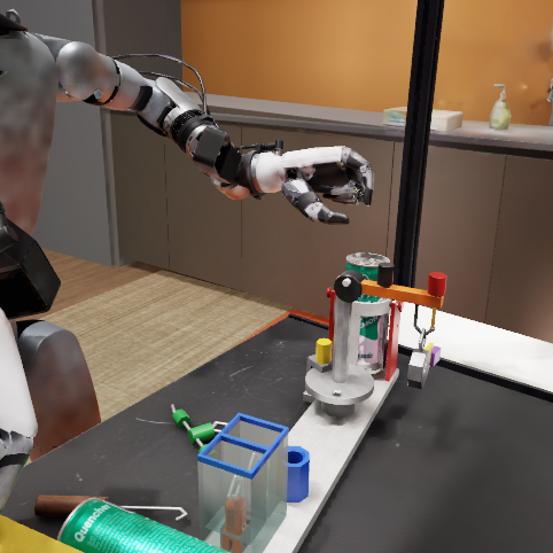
Find the depth of pixel (227,154). No need to be exact. Don't use digits. Answer: Seventy-five centimetres.
Find the depth of the green can at (365,352). No need to be exact. Don't use digits. Answer: Seventy centimetres.
Find the depth of the weight at (417,357). No need to be exact. Don't use digits. Answer: Fifty-eight centimetres.
Find the depth of the rod at (184,421). No need to be exact. Don't use digits. Answer: Sixty-four centimetres.
